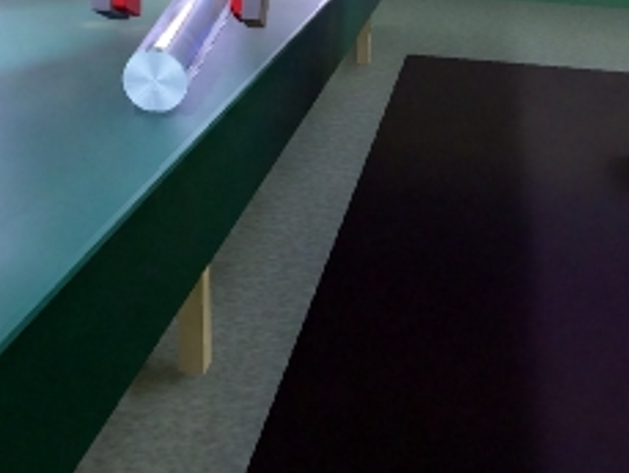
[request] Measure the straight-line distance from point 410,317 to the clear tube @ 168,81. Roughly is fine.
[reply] Between point 410,317 and the clear tube @ 168,81, the distance is 1.5 meters.
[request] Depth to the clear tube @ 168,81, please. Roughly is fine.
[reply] From the viewpoint of this photo, the clear tube @ 168,81 is 0.2 meters away.
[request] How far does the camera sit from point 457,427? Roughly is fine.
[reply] The z-distance from the camera to point 457,427 is 1.4 meters.
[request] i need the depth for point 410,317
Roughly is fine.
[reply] Point 410,317 is at a depth of 1.7 meters.
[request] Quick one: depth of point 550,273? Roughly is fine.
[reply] The scene depth at point 550,273 is 1.9 meters.
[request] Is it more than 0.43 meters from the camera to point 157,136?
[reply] no
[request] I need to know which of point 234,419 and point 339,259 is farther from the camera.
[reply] Comparing point 234,419 with point 339,259, the object at greater depth is point 339,259.
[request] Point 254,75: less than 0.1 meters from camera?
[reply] no
